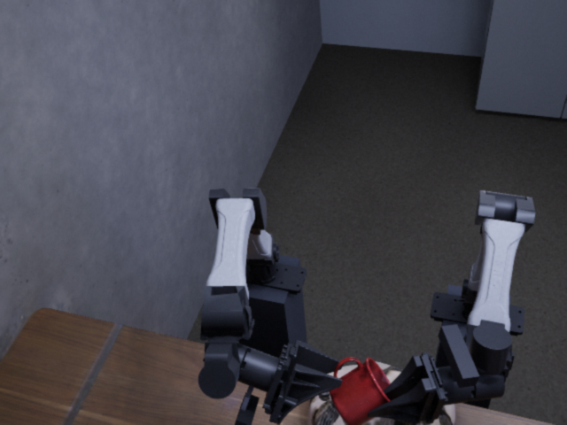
Between the red cup at 358,394 and point 472,257, which is nearer the lens?
red cup at 358,394

Which has the lower depth value, point 56,253 or point 159,391?
point 159,391

Say the depth of point 559,367. I need it in meters. Leave out the unit.
2.32

